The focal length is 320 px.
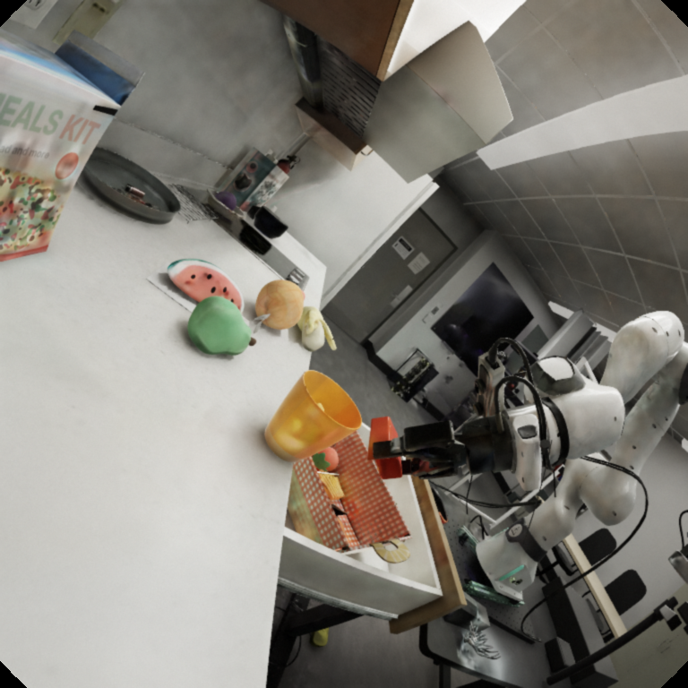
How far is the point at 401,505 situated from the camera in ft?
2.047

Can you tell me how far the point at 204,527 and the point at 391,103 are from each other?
94.9 centimetres

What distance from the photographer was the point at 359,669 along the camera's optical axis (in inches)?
33.07

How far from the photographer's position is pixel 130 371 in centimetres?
24.2

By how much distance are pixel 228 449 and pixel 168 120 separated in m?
0.797

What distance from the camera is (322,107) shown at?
110.7cm

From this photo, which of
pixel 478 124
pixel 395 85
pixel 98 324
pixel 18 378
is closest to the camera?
pixel 18 378

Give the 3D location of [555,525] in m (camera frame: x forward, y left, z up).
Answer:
(0.534, -0.476, -0.407)

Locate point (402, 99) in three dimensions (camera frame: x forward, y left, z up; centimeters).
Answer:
(62.9, -14.5, 60.3)

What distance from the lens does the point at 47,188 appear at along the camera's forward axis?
0.575ft

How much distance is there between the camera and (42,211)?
18.8 centimetres

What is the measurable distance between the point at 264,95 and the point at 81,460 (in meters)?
1.181

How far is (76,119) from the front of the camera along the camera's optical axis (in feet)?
0.496

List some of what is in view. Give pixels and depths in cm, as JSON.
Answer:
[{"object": "yellow banana toy", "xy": [312, 324], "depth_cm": 59.1}, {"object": "green pear toy", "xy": [215, 324], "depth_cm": 33.1}, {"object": "orange cup", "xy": [291, 442], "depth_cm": 30.2}, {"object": "black container", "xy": [269, 227], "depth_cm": 113.3}]

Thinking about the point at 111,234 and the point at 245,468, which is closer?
the point at 245,468

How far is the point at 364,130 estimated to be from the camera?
1.043 metres

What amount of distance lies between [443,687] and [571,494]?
130.3 cm

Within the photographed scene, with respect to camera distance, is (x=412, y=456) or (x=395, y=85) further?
(x=395, y=85)
